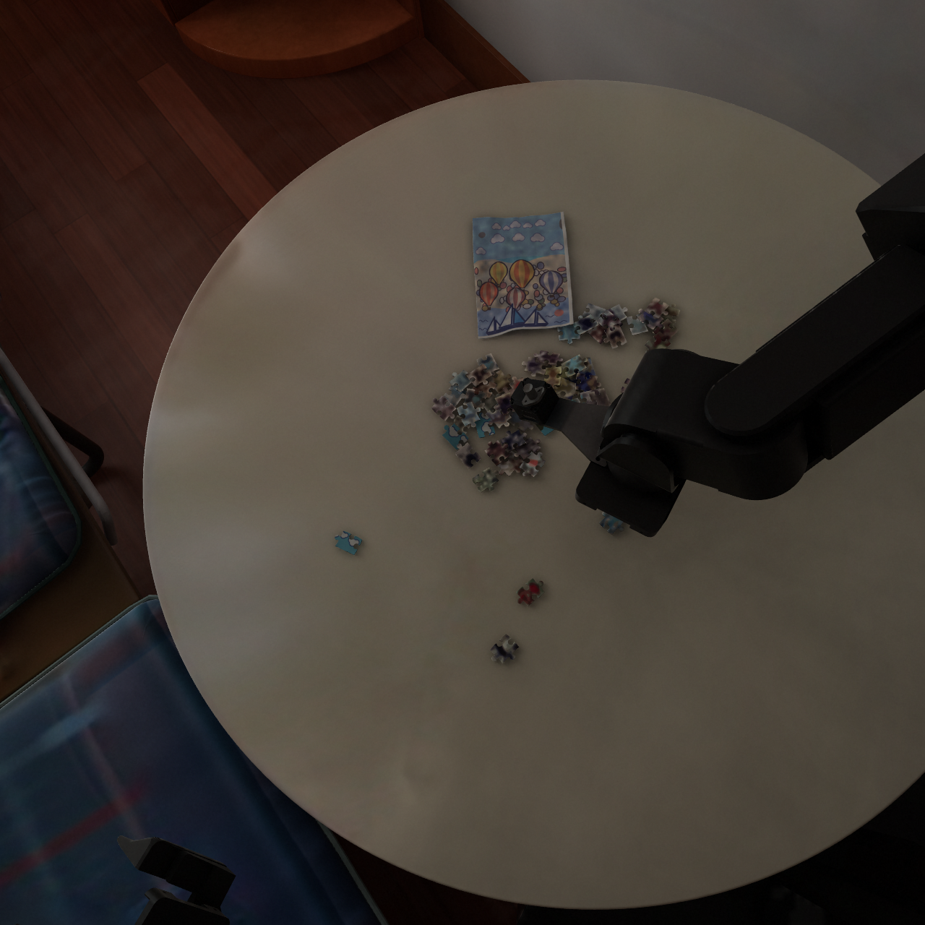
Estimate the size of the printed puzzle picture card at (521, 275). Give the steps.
Real size ≈ 9.4 cm
Edges: (474, 278), (570, 272)
Size in the image = √((570 − 474)² + (278 − 272)²) = 96 px
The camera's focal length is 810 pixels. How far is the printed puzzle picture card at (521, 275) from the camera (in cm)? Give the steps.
Depth = focal length × real size ÷ size in the image = 810 × 9.4 ÷ 96 = 79.3 cm
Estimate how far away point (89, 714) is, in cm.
81.1
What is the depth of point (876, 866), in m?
0.80
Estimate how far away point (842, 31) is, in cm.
96.4
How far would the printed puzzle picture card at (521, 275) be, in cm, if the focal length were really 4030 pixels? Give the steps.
Depth = focal length × real size ÷ size in the image = 4030 × 9.4 ÷ 96 = 394.6 cm
